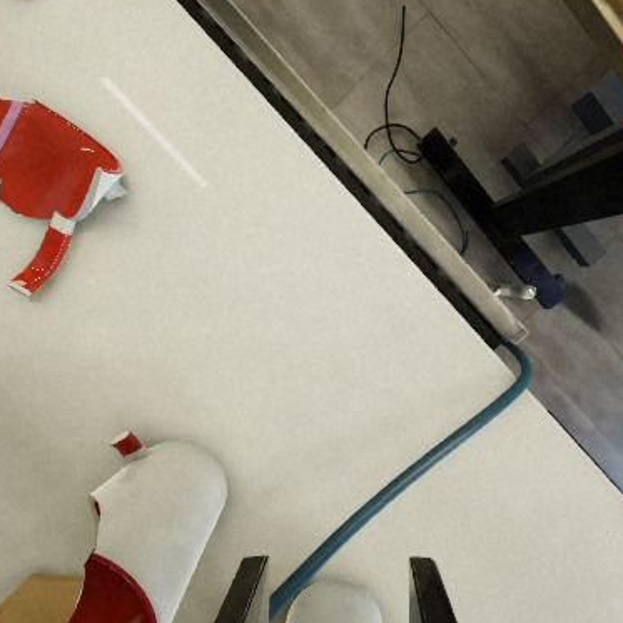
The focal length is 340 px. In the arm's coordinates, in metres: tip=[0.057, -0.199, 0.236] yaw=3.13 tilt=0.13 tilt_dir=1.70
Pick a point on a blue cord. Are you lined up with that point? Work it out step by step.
Blue cord: pixel (354, 526)
Where the gripper would land: (342, 391)
Offset right in the picture ≈ 0.008 m
Offset up in the picture ≈ -0.053 m
Picture right, in the arm's axes = (cos(yaw), sin(yaw)) = (cos(3.13), sin(3.13)) = (-1.000, 0.012)
Picture up, in the arm's axes = (-sin(yaw), cos(yaw)) = (-0.012, -1.000)
Move = offset right × picture right + offset up × picture up = 0.008 × (-1.000, 0.012) + (-0.053) × (-0.012, -1.000) = (-0.007, 0.053) m
New position = tip + move = (0.057, -0.199) + (-0.007, 0.053) = (0.050, -0.146) m
Distance to move = √((-0.007)² + 0.053²) = 0.053 m
Lined up (within 0.02 m)? 0.053 ≥ 0.02, so no
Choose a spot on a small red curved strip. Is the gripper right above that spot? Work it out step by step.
Small red curved strip: pixel (49, 266)
Where the gripper would land: (342, 391)
Offset right in the picture ≈ -0.204 m
Offset up in the picture ≈ 0.096 m
Picture right, in the arm's axes = (cos(yaw), sin(yaw)) = (cos(3.13), sin(3.13)) = (-1.000, 0.012)
Picture up, in the arm's axes = (-sin(yaw), cos(yaw)) = (-0.012, -1.000)
Move = offset right × picture right + offset up × picture up = -0.204 × (-1.000, 0.012) + 0.096 × (-0.012, -1.000) = (0.203, -0.098) m
New position = tip + move = (0.057, -0.199) + (0.203, -0.098) = (0.260, -0.297) m
Distance to move = √(0.203² + (-0.098)²) = 0.225 m
Lined up (within 0.02 m)? 0.225 ≥ 0.02, so no
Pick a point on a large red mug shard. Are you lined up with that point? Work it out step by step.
Large red mug shard: pixel (67, 172)
Where the gripper would land: (342, 391)
Offset right in the picture ≈ -0.189 m
Offset up in the picture ≈ 0.160 m
Picture right, in the arm's axes = (cos(yaw), sin(yaw)) = (cos(3.13), sin(3.13)) = (-1.000, 0.012)
Picture up, in the arm's axes = (-sin(yaw), cos(yaw)) = (-0.012, -1.000)
Move = offset right × picture right + offset up × picture up = -0.189 × (-1.000, 0.012) + 0.160 × (-0.012, -1.000) = (0.187, -0.162) m
New position = tip + move = (0.057, -0.199) + (0.187, -0.162) = (0.244, -0.361) m
Distance to move = √(0.187² + (-0.162)²) = 0.247 m
Lined up (within 0.02 m)? 0.247 ≥ 0.02, so no
